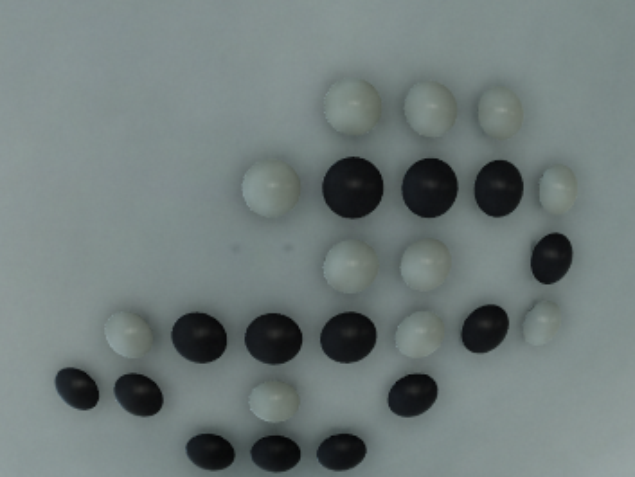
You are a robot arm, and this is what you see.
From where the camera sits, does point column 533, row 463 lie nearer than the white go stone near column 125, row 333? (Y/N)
N
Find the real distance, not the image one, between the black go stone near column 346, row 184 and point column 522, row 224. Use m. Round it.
About 0.06 m
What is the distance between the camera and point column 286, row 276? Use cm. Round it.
About 14 cm
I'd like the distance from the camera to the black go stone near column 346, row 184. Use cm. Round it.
About 13 cm
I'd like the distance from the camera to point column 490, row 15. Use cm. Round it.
About 12 cm
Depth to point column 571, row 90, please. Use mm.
About 130 mm
